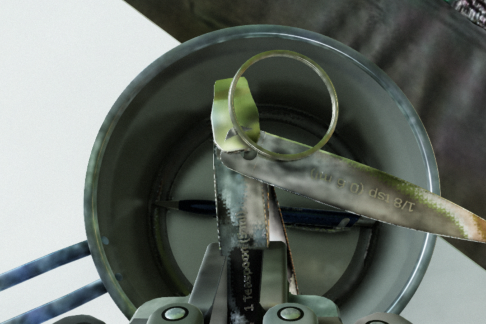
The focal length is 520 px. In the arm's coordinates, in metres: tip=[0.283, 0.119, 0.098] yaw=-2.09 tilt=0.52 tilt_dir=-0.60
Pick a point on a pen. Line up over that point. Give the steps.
Pen: pixel (327, 218)
Spot straight below the gripper: (256, 279)
Offset right in the picture ≈ 0.046 m
Offset up in the picture ≈ 0.038 m
Picture right, in the arm's axes = (cos(yaw), sin(yaw)) = (cos(-2.09), sin(-2.09)) = (-0.496, -0.868)
Picture up, in the arm's axes = (-sin(yaw), cos(yaw)) = (0.868, -0.496)
Move = offset right × picture right + offset up × picture up = 0.046 × (-0.496, -0.868) + 0.038 × (0.868, -0.496) = (0.010, -0.059) m
Target = tip + move = (0.283, 0.119) + (0.010, -0.059) = (0.293, 0.060) m
Length of the move = √(0.010² + (-0.059)²) = 0.060 m
Lined up before moving (within 0.02 m)? 0.060 ≥ 0.02, so no
